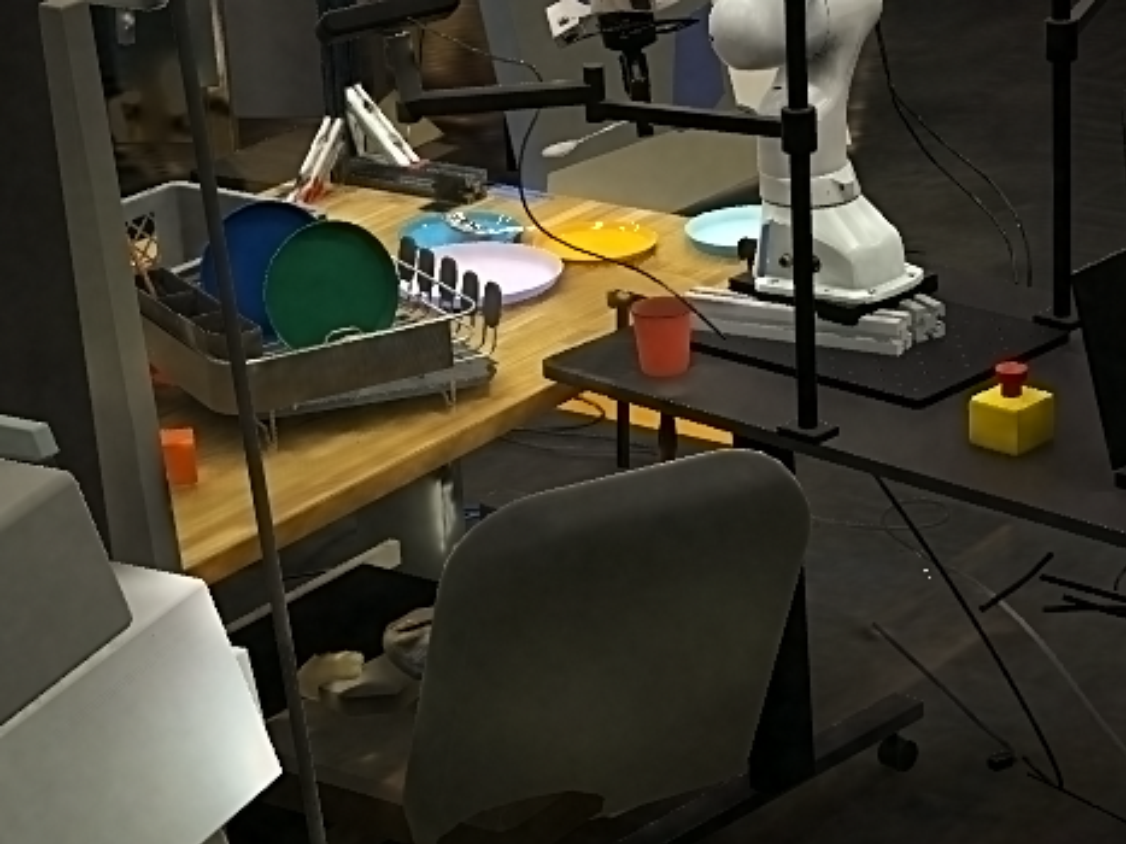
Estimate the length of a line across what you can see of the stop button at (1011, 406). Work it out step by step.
Physical span ≈ 10.8 cm
Opposite edges: (1011, 361), (1011, 455)
Span in the image = 455 − 361 = 94 px
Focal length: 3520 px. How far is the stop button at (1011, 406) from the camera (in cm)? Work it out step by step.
Distance = focal length × physical span ÷ span in the image = 3520 × 10.8 ÷ 94 = 404.4 cm
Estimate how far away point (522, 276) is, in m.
4.875
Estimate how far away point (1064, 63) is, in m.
4.251
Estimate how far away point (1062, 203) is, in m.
4.320
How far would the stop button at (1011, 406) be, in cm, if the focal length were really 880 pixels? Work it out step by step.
Distance = focal length × physical span ÷ span in the image = 880 × 10.8 ÷ 94 = 101.1 cm
